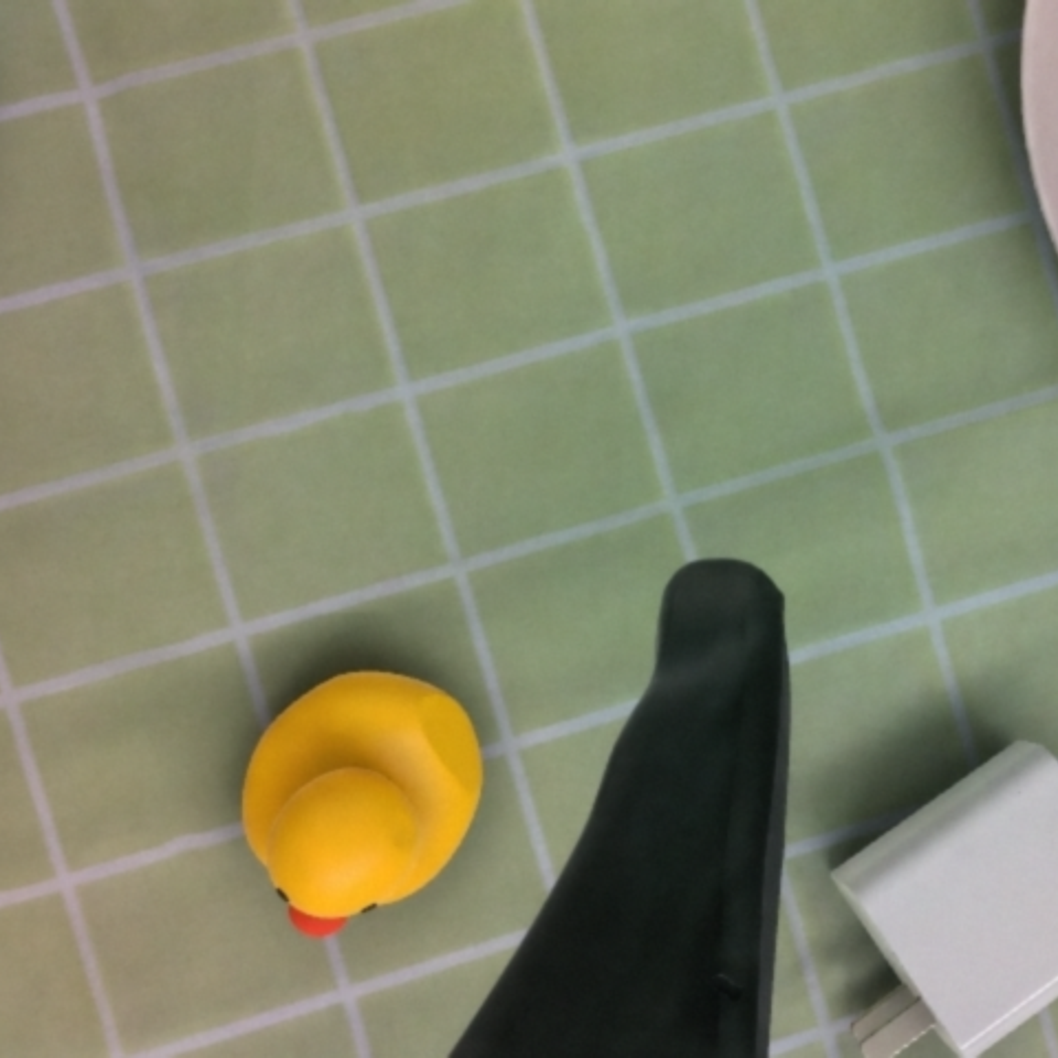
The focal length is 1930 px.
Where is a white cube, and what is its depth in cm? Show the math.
Position in the image: (1032, 915)
Edges: (901, 824), (1035, 1013)
Size in the image = sqrt((1035 - 901)**2 + (1013 - 824)**2) = 232 px
Actual size ~ 4.7 cm
Distance = focal length * actual size / size in the image = 1930 * 4.7 / 232 = 39.1 cm
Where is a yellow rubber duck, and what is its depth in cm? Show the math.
Position in the image: (331, 783)
Edges: (253, 849), (473, 730)
Size in the image = sqrt((473 - 253)**2 + (849 - 730)**2) = 250 px
Actual size ~ 5.0 cm
Distance = focal length * actual size / size in the image = 1930 * 5.0 / 250 = 38.6 cm
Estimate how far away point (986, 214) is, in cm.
42.5
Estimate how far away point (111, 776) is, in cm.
40.0
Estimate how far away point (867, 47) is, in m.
0.422
